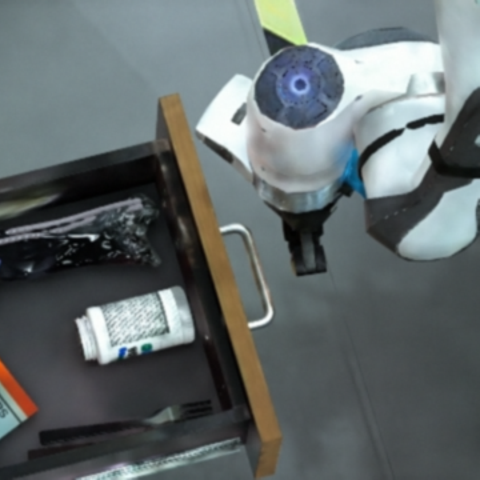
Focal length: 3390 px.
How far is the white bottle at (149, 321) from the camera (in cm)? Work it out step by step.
Physical span ~ 10.6 cm
Edges: (77, 340), (190, 312)
Span in the image = sqrt((190 - 77)**2 + (340 - 312)**2) = 116 px
Distance from the camera = focal length * physical span / span in the image = 3390 * 10.6 / 116 = 309.8 cm
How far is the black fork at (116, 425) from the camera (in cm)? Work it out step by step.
Physical span ~ 15.9 cm
Edges: (40, 440), (211, 407)
Span in the image = sqrt((211 - 40)**2 + (440 - 407)**2) = 174 px
Distance from the camera = focal length * physical span / span in the image = 3390 * 15.9 / 174 = 309.8 cm
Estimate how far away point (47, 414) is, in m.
3.091
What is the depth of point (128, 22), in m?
4.006
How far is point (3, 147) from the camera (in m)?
3.951
